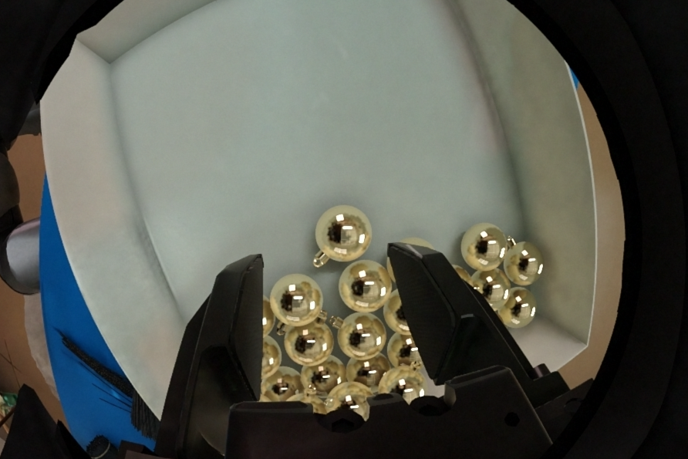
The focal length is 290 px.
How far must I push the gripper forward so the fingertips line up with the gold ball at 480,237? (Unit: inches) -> approximately 1.5 in
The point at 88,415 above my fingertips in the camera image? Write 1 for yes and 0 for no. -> 0
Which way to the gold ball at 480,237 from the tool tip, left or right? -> right
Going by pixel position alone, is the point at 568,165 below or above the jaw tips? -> above
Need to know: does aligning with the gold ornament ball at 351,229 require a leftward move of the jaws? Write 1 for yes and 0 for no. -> 0
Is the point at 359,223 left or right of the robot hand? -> right
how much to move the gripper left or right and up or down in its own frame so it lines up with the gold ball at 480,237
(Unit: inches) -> 3.7 in right, then 0.8 in down
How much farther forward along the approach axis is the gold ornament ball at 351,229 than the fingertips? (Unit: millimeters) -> approximately 36 mm
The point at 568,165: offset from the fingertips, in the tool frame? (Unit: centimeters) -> 14.1 cm right, then 3.3 cm up, then 2.3 cm forward
